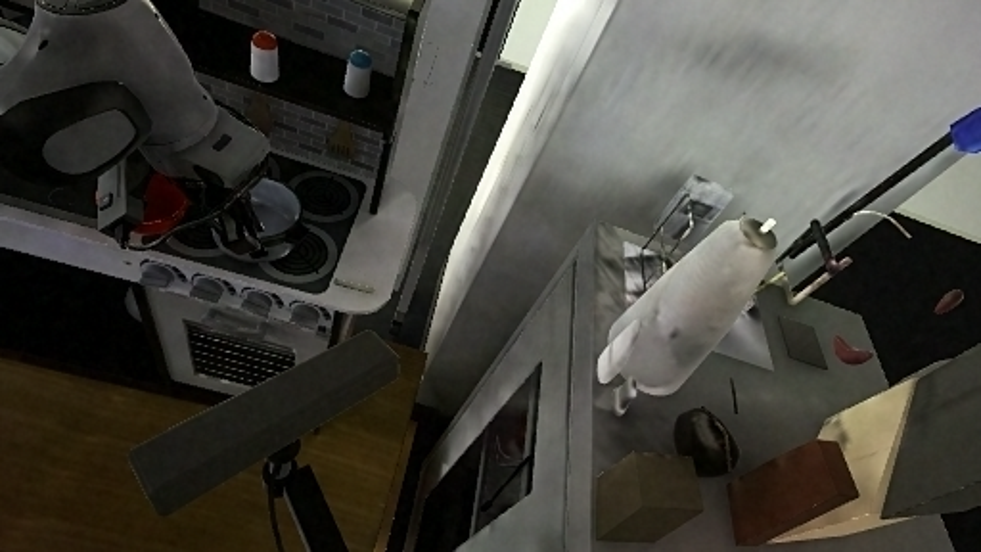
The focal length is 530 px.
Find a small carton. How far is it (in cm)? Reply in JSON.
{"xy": [648, 483], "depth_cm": 44.1}
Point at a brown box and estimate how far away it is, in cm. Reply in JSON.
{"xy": [757, 520], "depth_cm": 50.1}
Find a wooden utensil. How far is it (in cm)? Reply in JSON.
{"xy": [338, 142], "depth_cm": 88.6}
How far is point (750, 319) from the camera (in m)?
0.73
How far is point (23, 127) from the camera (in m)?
0.41
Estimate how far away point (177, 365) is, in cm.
100.3
